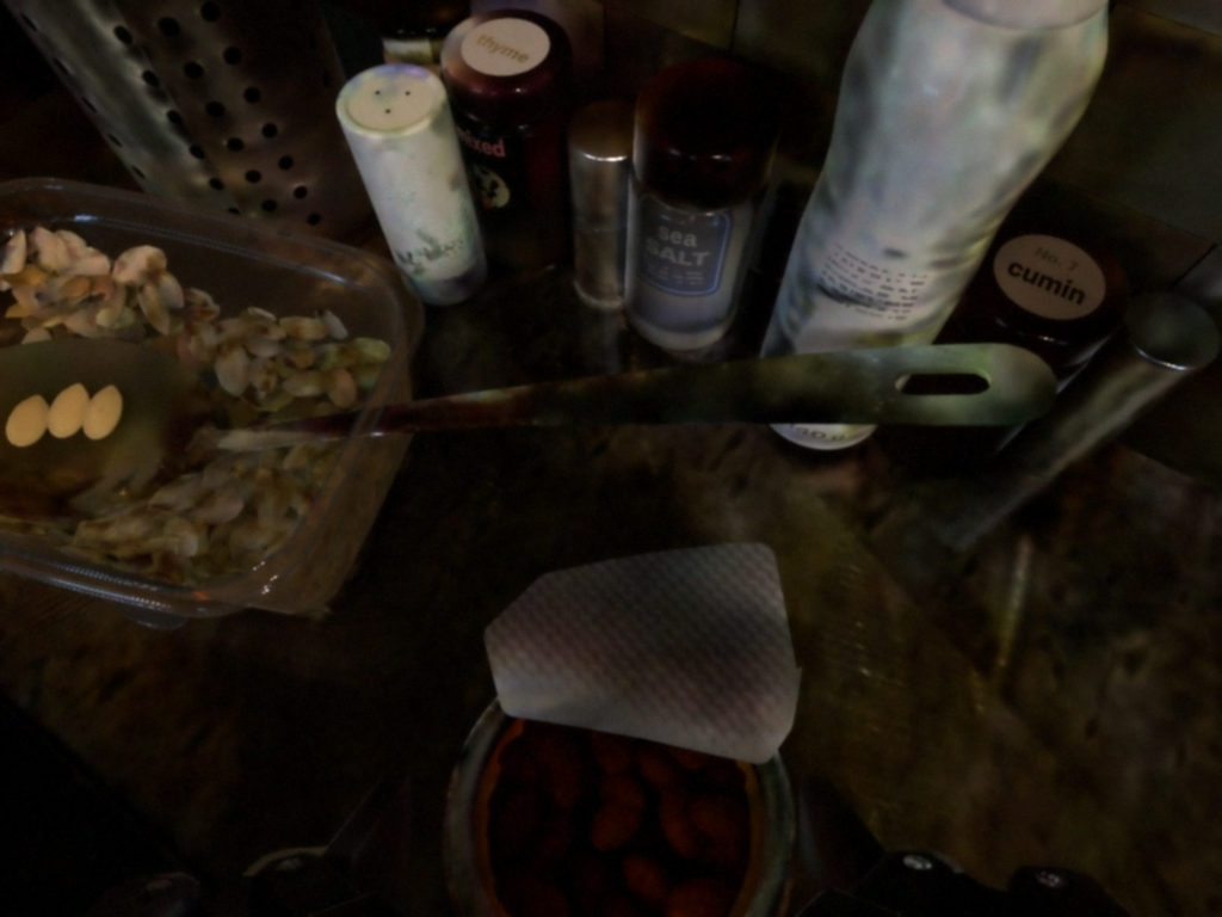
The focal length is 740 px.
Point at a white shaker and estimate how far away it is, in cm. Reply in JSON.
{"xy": [427, 207], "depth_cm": 27.0}
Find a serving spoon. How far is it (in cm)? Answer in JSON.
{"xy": [1018, 373], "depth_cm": 16.3}
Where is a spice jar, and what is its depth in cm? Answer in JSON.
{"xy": [674, 277], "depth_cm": 26.7}
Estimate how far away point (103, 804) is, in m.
0.231
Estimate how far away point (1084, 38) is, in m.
0.144
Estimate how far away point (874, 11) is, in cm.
16.1
